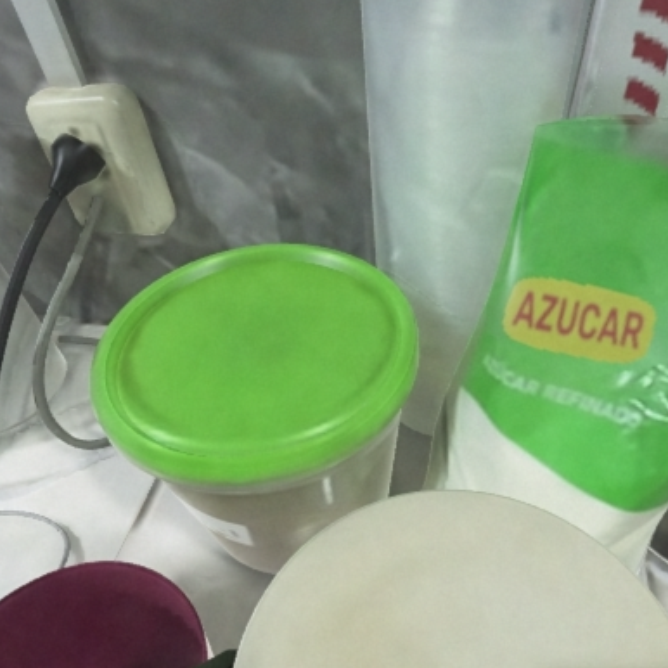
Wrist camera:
camera range to point x=205, y=312: 27 centimeters
point x=559, y=28 depth: 21 centimeters
point x=520, y=40 camera depth: 21 centimeters
point x=334, y=295 z distance from camera: 27 centimeters
point x=485, y=167 depth: 23 centimeters
